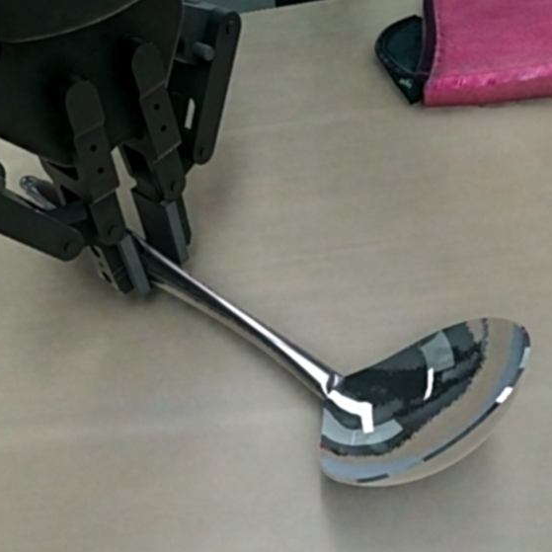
What is the direct line distance between the silver utensil seen at (460, 367) and the pink cloth seen at (545, 18)? I need it in meters.
Answer: roughly 0.252 m
How far away from the viewer does the silver utensil seen at (460, 367) sit? I need it in meters.
Answer: roughly 0.201 m
Range to the pink cloth seen at (545, 18)? I need it in meters.
Answer: roughly 0.355 m
How far is the surface at (394, 100) from me, looking through this camera? I need it in meters.
Answer: roughly 0.355 m
How far away does the surface at (379, 122) sit from the point where this was shot? I need it in meters.
Answer: roughly 0.342 m
Is the surface at (465, 274) out past 0.5 m from the camera? Reply YES or NO.
Answer: NO
Tell which is farther away: the surface at (542, 144) or the surface at (102, 322).
Answer: the surface at (542, 144)
